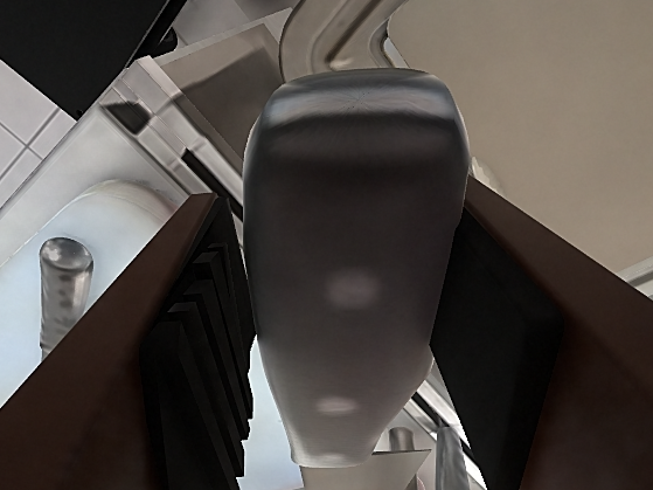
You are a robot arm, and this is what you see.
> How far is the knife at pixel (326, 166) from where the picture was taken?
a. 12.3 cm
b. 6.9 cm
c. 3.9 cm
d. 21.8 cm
c. 3.9 cm
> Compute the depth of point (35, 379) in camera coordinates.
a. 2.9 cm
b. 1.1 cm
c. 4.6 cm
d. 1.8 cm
a. 2.9 cm
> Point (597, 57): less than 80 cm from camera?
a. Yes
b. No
a. Yes
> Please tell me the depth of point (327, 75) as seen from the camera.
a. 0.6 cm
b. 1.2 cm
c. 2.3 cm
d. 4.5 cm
d. 4.5 cm
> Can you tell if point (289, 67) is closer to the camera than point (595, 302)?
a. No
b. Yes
a. No
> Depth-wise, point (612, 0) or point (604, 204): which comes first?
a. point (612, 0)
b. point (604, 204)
a. point (612, 0)
